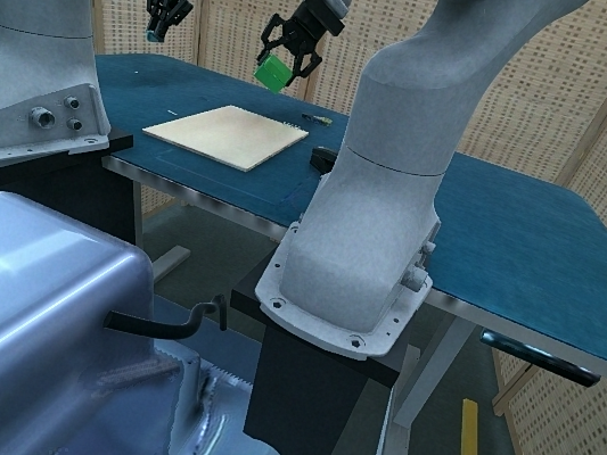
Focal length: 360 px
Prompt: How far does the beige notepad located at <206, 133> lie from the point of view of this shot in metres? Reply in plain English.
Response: Somewhere near 0.708 meters.

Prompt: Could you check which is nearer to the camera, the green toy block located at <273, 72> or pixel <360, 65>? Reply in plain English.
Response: the green toy block located at <273, 72>

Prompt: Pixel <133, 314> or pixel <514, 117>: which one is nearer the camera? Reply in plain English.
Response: Pixel <133, 314> sits closer.

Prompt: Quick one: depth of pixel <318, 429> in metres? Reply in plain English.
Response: I'd say 0.506 meters.

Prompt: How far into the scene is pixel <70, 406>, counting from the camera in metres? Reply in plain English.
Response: Pixel <70, 406> sits about 0.303 meters away.

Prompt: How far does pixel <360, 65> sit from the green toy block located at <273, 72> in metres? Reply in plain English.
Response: Somewhere around 0.622 meters.

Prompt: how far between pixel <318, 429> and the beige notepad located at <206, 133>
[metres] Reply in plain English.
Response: The distance is about 0.549 meters.

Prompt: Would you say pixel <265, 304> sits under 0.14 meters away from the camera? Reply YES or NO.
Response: NO

